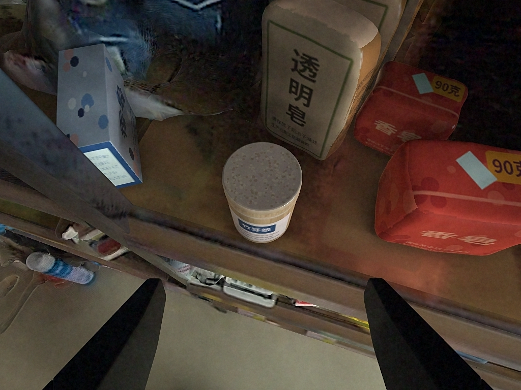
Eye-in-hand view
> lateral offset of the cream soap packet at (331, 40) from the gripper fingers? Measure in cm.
3.7 cm to the right
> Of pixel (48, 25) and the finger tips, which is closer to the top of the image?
Pixel (48, 25)
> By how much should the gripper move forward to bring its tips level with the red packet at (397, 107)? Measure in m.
0.149 m
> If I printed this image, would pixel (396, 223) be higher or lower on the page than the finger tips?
Higher
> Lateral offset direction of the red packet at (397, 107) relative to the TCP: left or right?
Right
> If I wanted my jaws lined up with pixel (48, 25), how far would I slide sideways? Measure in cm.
17.2 cm to the left
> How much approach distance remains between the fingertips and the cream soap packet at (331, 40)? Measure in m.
0.117 m
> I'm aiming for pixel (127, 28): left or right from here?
Left
